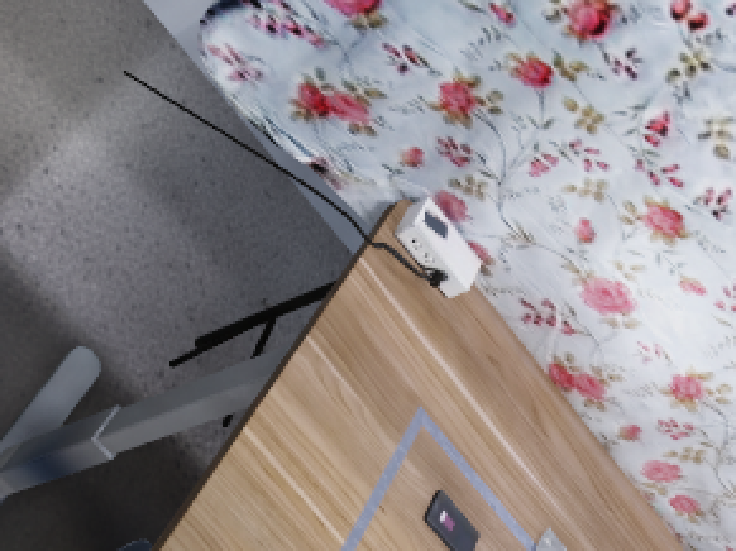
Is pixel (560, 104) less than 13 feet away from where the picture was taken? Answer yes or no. yes
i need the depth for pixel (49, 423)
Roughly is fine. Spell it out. eight feet
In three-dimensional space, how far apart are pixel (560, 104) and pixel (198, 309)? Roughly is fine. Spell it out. four feet
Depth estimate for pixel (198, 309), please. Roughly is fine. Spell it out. nine feet
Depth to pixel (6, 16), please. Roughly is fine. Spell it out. nine feet
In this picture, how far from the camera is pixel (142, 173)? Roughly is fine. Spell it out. nine feet
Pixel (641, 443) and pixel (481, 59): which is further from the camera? pixel (641, 443)
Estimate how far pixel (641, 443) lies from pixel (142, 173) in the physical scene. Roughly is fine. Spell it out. four feet
